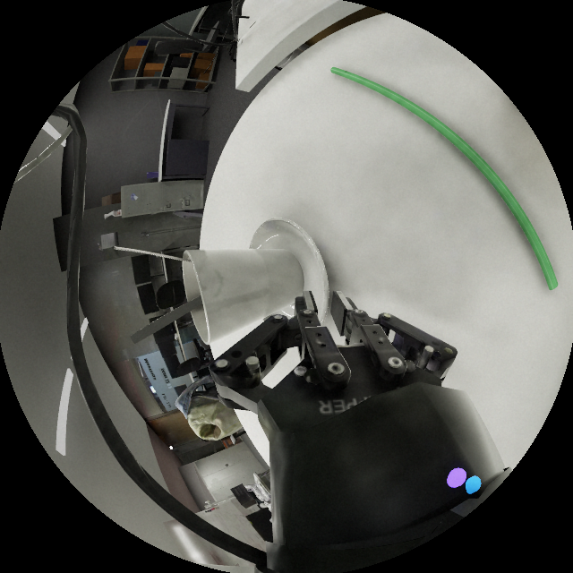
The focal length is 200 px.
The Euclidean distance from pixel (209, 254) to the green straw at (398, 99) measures 0.194 metres.
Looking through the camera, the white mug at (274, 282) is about 0.179 metres away.
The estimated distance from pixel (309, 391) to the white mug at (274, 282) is 0.120 metres.
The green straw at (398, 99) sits 0.084 metres from the camera.
